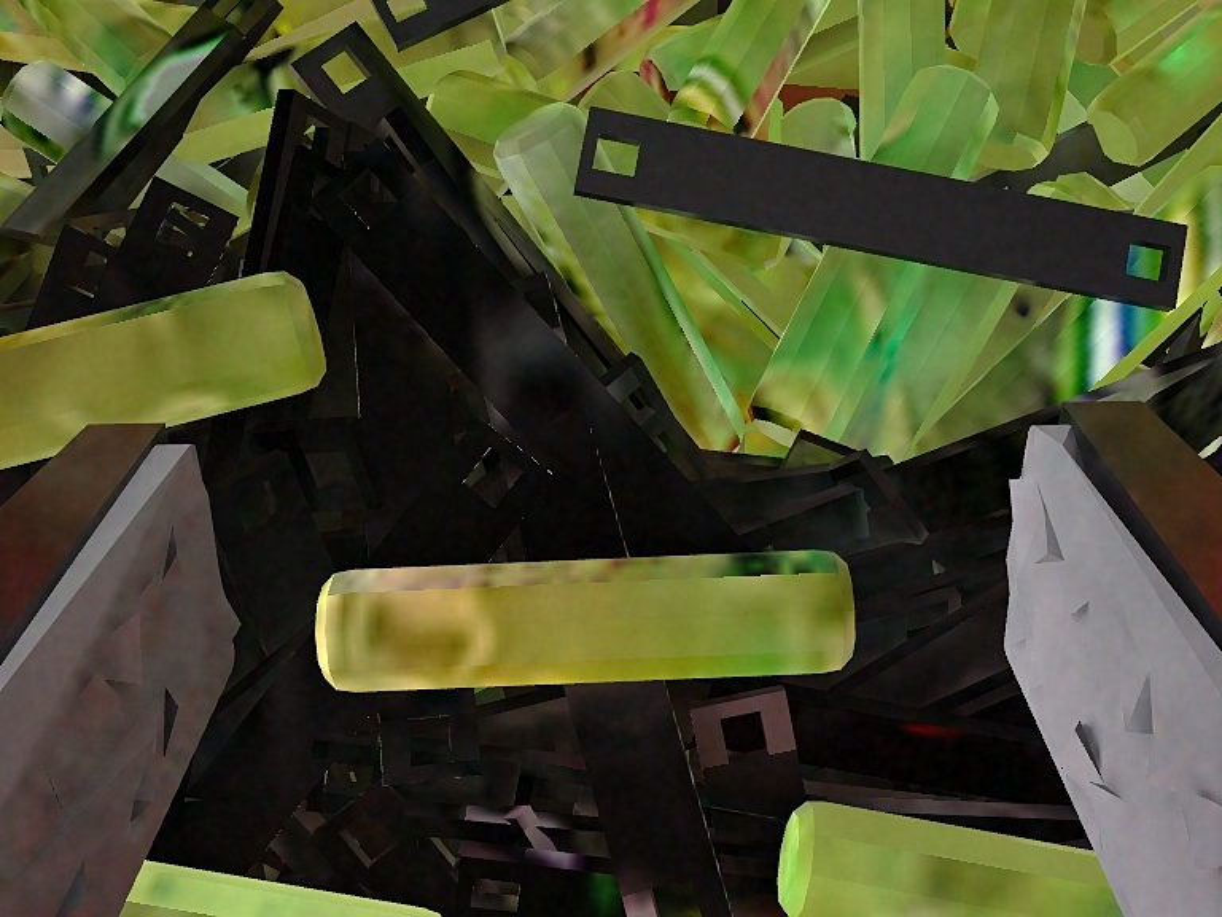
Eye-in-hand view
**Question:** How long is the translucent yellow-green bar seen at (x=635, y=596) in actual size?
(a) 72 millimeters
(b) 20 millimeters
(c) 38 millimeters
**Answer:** c

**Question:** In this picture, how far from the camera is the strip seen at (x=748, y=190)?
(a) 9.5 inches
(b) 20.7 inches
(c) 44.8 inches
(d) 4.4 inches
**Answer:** d

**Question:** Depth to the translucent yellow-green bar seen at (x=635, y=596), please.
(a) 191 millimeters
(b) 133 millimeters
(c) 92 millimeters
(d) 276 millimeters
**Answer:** c

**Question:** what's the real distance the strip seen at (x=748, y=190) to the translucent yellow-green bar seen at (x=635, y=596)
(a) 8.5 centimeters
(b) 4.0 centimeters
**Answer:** b

